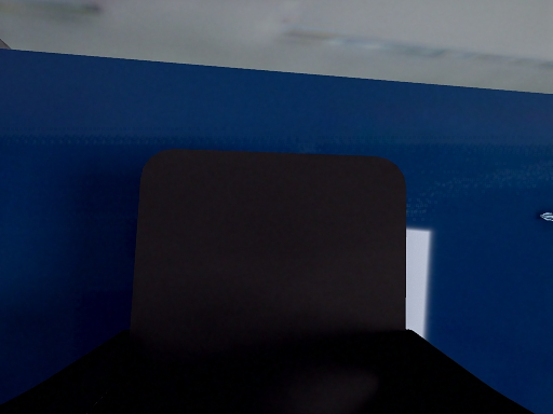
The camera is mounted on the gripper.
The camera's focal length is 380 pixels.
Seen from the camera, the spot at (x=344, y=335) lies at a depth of 10.4 centimetres.
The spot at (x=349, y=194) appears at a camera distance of 10.8 centimetres.
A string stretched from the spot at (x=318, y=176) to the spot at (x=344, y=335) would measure 4.5 centimetres.
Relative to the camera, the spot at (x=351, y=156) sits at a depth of 10.9 centimetres.
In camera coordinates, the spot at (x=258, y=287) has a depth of 10.5 centimetres.
